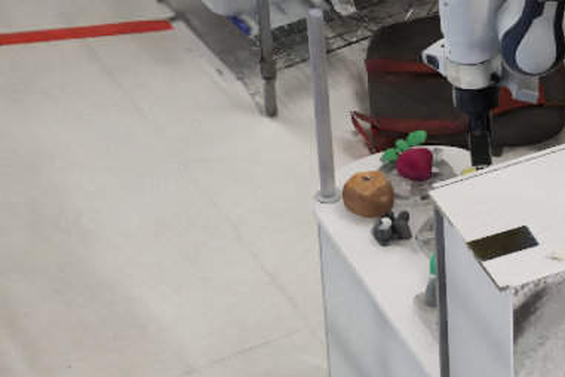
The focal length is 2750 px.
What's the minimum gripper opening that fits around the brown plush at (358, 190)? Spell it out. -> eight centimetres
What distance separates the small grey toy animal at (401, 229) from the plush beet at (408, 159)? Spell it out. -> fourteen centimetres
